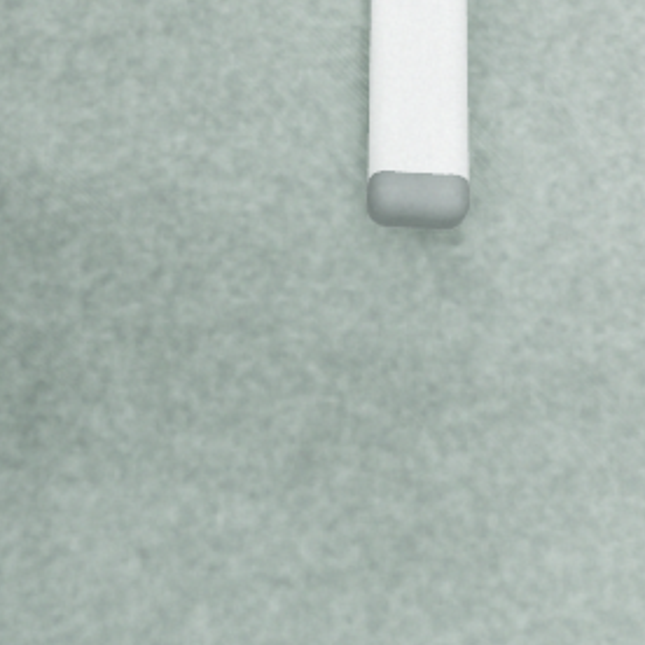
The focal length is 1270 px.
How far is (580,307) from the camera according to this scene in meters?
0.782

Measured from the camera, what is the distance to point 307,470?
28.96 inches

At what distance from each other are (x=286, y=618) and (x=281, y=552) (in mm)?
37

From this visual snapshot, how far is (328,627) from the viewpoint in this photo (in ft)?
2.312

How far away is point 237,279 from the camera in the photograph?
0.775m

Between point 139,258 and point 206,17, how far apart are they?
0.176m

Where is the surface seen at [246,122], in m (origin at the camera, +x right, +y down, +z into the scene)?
(-0.048, -0.127, 0.814)

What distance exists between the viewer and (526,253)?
0.793 metres

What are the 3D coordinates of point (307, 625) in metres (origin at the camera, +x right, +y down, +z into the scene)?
(-0.008, 0.169, 0.704)

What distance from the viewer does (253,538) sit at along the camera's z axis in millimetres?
720

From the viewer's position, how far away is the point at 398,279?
0.781 meters

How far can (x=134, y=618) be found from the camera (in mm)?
701

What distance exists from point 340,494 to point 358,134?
235 mm

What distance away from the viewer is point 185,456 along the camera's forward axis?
2.410 feet

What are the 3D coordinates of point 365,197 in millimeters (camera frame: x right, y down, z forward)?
(27, -77, 782)
